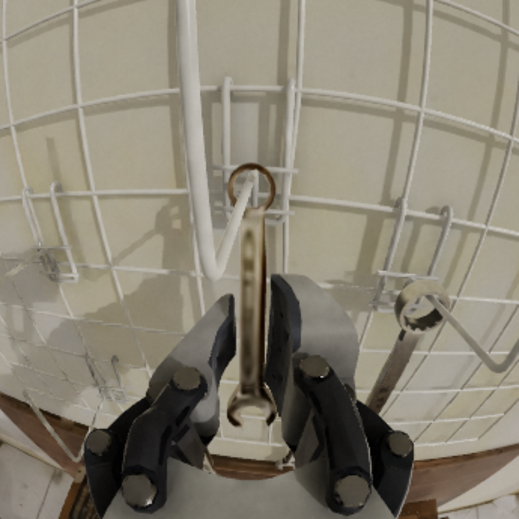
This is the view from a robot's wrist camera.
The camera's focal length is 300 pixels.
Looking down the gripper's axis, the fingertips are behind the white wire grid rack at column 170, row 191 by 4.8 cm.
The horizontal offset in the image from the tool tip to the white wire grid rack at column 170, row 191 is 4.1 cm left.
